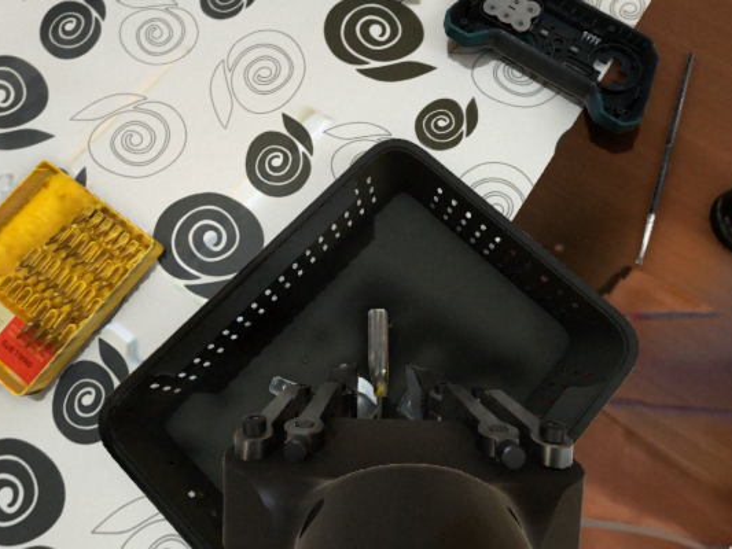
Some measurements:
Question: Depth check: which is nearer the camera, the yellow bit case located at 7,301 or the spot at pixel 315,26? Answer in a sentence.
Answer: Weighing the yellow bit case located at 7,301 against the spot at pixel 315,26 for camera distance, the nearer is the yellow bit case located at 7,301.

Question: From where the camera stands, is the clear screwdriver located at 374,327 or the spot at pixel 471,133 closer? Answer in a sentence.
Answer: Looking at the clear screwdriver located at 374,327 and the spot at pixel 471,133, what sits nearer the lens is the clear screwdriver located at 374,327.

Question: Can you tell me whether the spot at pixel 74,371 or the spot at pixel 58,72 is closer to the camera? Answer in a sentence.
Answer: Looking at the spot at pixel 74,371 and the spot at pixel 58,72, what sits nearer the lens is the spot at pixel 74,371.

